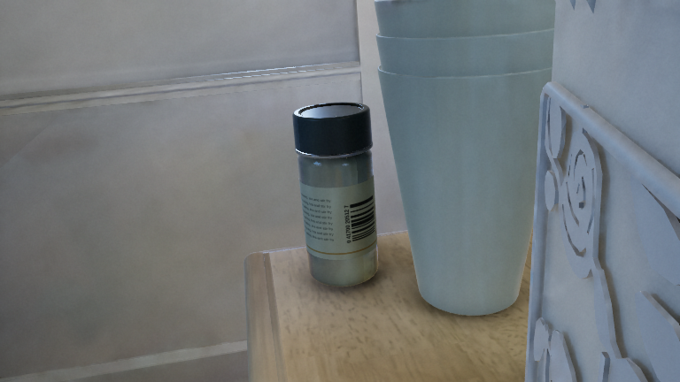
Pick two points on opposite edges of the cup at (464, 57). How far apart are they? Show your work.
Real size: about 1.6 cm
Edge pixels: (464, 36), (465, 76)
Apparent size = sqrt((465 - 464)^2 + (76 - 36)^2) = 40 px
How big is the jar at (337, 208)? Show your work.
Real size: about 10.8 cm
Edge pixels: (330, 102), (343, 286)
Apparent size = sqrt((343 - 330)^2 + (286 - 102)^2) = 184 px
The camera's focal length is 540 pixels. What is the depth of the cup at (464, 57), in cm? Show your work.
Distance = focal length * real size / apparent size = 540 * 1.6 / 40 = 21.6 cm
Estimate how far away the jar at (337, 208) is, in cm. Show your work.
Distance = focal length * real size / apparent size = 540 * 10.8 / 184 = 31.7 cm
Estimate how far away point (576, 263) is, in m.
0.141
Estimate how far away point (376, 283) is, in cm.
32.7
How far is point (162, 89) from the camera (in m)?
1.264
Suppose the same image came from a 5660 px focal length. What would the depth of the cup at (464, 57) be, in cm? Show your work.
Distance = focal length * real size / apparent size = 5660 * 1.6 / 40 = 226.4 cm
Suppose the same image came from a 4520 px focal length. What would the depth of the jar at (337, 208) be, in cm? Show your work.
Distance = focal length * real size / apparent size = 4520 * 10.8 / 184 = 265.3 cm
